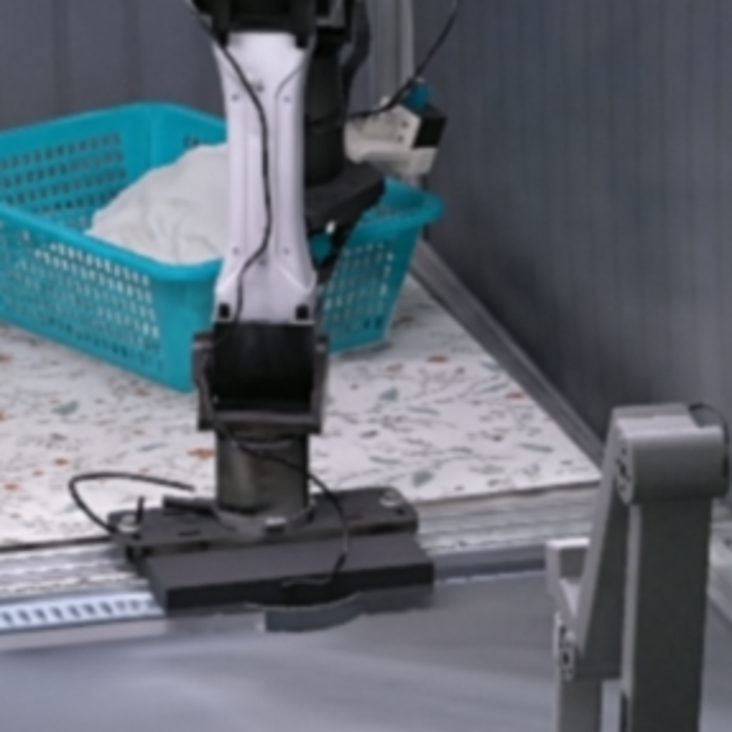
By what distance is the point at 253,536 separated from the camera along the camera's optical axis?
4.10 meters

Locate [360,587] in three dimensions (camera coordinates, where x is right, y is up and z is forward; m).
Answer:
(-0.003, -0.144, 4.070)

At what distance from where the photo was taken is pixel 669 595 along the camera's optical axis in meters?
3.33

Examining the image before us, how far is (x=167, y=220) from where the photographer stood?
4564 millimetres

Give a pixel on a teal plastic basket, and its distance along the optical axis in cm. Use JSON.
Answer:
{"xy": [179, 304], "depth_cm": 438.7}

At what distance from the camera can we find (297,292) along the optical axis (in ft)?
13.38

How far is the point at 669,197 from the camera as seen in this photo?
4234mm

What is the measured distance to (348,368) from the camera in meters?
4.49

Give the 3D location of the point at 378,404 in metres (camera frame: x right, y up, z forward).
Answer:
(0.009, -0.027, 4.417)

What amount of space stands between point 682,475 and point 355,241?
1.17 meters

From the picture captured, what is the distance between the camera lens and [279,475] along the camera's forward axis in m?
4.10

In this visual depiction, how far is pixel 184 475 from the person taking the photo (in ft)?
14.04

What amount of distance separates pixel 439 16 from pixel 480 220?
16.3 cm

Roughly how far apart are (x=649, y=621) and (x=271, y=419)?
79.8cm
